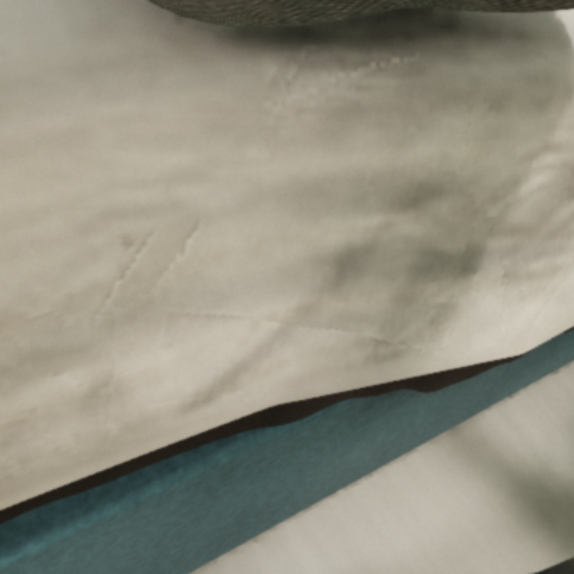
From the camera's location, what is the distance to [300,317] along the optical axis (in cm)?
40.6

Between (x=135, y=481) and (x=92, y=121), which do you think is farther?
(x=135, y=481)

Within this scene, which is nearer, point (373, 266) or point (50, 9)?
point (50, 9)

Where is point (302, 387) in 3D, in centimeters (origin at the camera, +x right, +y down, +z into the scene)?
(0.7, 4.6, 45.2)

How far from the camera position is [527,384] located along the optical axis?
0.851m

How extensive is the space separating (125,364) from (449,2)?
16.4 centimetres

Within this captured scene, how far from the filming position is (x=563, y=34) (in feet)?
1.408

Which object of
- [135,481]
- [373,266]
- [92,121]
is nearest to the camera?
[92,121]

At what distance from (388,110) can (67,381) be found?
0.485 feet

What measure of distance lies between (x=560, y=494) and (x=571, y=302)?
0.224m

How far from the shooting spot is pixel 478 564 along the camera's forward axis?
2.417 feet

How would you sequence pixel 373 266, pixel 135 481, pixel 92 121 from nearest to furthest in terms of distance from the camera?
1. pixel 92 121
2. pixel 373 266
3. pixel 135 481

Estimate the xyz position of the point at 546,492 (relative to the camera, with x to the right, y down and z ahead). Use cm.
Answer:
(21.5, 17.0, 80.5)

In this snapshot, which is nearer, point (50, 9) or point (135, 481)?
point (50, 9)

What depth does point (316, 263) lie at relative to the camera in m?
0.386

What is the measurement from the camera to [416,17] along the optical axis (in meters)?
0.363

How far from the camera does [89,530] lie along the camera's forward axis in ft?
1.509

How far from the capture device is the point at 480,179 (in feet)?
1.435

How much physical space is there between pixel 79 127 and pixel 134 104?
0.018 metres

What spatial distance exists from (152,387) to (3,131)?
140 mm

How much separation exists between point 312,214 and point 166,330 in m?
0.068

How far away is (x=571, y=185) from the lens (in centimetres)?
50.6

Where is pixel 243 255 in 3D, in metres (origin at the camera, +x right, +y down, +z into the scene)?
(-0.015, -0.011, 0.352)
